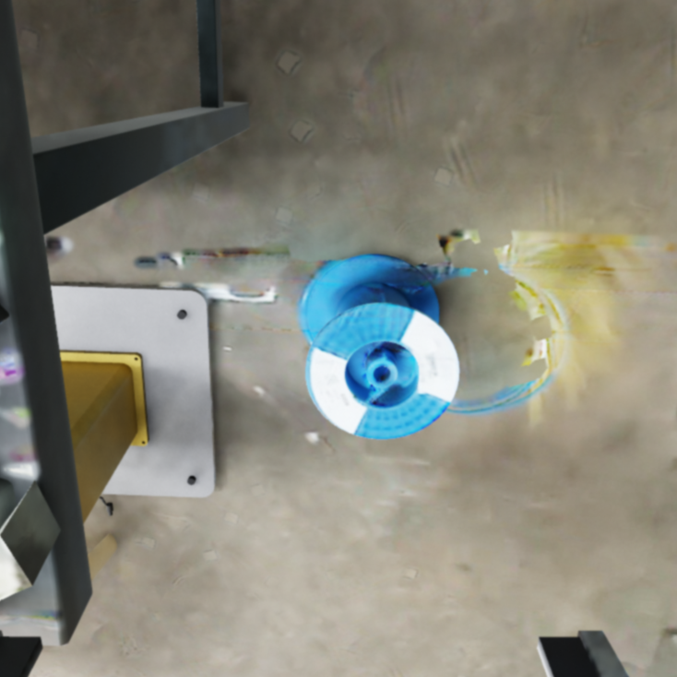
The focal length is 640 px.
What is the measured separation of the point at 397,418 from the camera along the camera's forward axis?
982 mm

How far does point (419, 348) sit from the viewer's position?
0.938m

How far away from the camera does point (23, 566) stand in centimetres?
23.0

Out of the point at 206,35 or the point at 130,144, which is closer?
the point at 130,144

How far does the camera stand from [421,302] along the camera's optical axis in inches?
46.25

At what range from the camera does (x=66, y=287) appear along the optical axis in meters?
1.154

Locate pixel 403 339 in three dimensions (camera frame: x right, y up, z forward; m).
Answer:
(0.094, -0.002, 0.934)

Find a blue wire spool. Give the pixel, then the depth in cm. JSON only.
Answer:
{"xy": [384, 309], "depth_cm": 91.7}

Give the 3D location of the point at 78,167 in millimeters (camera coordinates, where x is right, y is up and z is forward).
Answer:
(-153, 101, 378)

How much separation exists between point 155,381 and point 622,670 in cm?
118.0

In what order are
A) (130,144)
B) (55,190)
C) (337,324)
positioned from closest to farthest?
(55,190) < (130,144) < (337,324)

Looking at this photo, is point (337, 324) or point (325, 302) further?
point (325, 302)

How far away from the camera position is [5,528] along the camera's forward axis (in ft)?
0.746

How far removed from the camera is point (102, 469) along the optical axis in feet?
3.495

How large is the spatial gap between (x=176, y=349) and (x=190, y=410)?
0.131 metres

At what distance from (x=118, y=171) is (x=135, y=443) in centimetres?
90.8

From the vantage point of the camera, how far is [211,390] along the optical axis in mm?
1241

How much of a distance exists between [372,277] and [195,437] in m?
0.471
